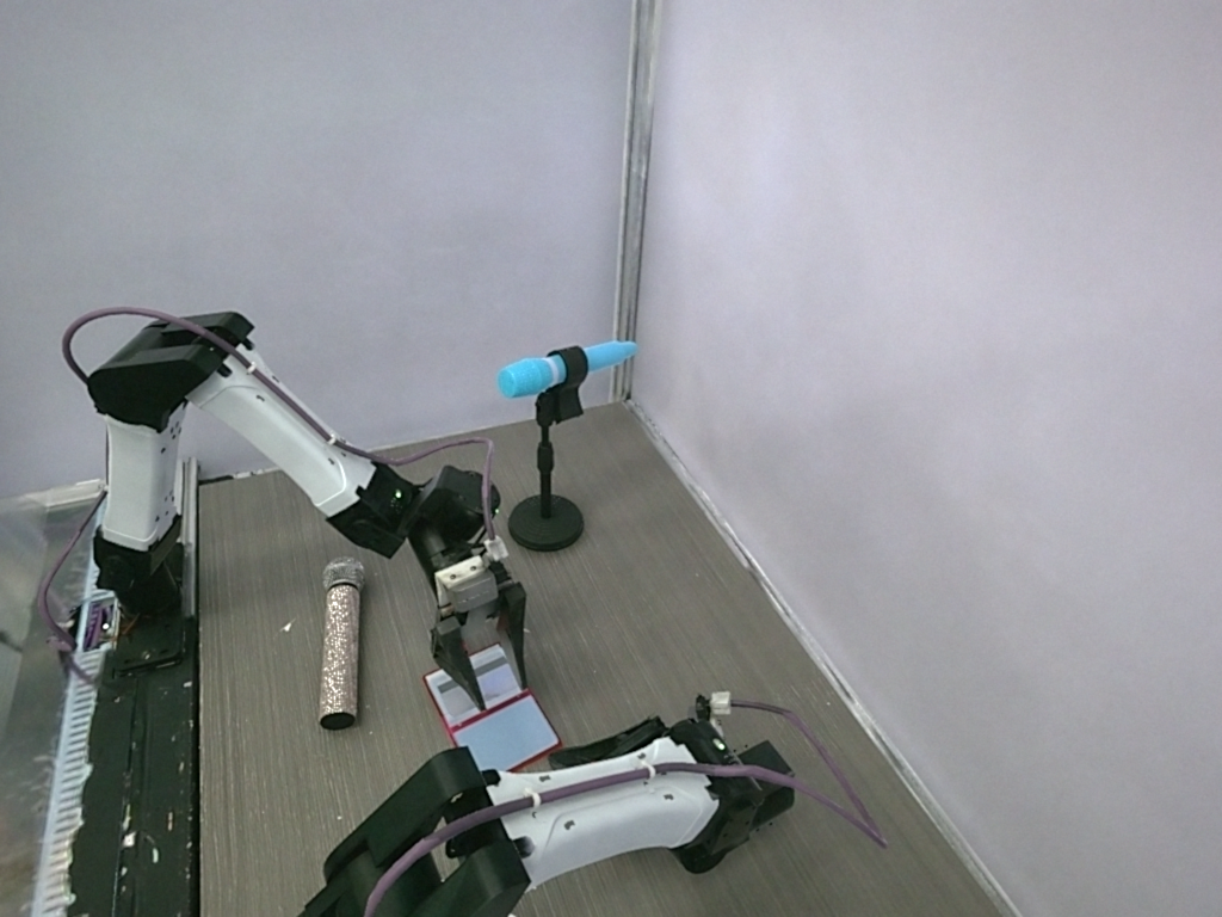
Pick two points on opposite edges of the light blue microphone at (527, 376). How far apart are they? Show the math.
True span ≈ 8.9 cm
Edge pixels: (497, 382), (565, 370)
Span in pixels = √((565 − 497)² + (382 − 370)²) = 69 px
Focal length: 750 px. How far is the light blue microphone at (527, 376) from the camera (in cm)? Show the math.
Depth = focal length × true span / span in pixels = 750 × 8.9 / 69 = 96.7 cm
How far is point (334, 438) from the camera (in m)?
0.752
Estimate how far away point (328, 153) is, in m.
1.005
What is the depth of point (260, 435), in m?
0.726
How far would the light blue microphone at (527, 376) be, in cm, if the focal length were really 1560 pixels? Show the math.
Depth = focal length × true span / span in pixels = 1560 × 8.9 / 69 = 201.2 cm
